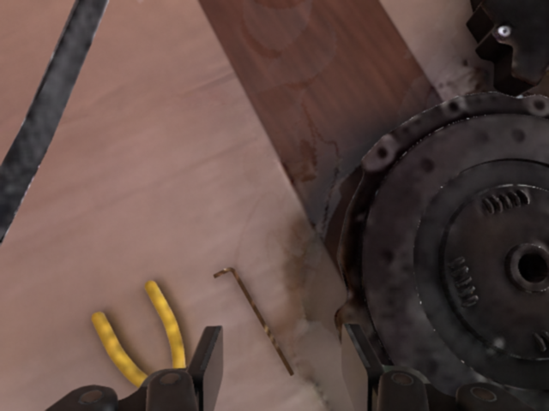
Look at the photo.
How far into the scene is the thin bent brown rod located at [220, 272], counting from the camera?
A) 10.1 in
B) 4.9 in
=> A
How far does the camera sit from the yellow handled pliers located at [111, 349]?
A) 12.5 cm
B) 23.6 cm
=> B
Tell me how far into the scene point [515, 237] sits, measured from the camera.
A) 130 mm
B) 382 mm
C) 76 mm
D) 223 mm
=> D
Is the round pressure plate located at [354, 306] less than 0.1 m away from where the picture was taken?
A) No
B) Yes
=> A
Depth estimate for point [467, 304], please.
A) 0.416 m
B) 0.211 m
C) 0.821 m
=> B
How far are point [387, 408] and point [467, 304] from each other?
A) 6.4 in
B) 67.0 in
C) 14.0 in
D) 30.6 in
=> A
